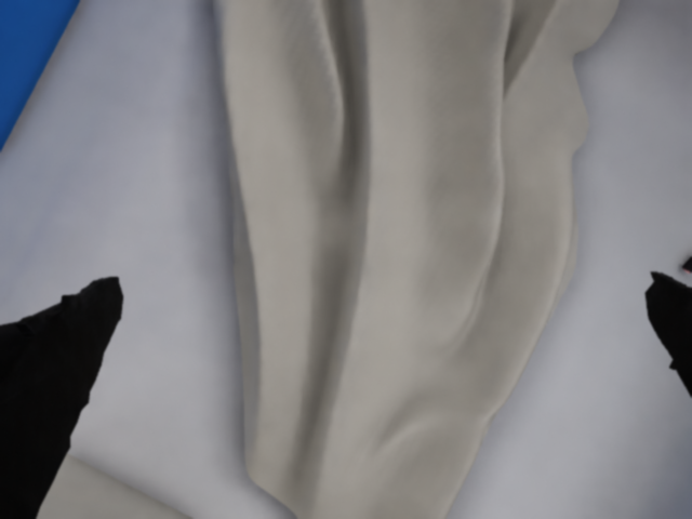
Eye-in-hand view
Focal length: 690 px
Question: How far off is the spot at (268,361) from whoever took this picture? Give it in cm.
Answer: 20.5 cm.

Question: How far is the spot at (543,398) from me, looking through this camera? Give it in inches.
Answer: 9.3 in.

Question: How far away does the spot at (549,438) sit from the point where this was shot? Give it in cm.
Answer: 23.6 cm.

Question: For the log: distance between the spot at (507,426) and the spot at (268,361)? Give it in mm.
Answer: 88 mm.

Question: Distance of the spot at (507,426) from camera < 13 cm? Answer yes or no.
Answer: No.

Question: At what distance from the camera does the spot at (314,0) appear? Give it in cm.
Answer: 20.8 cm.

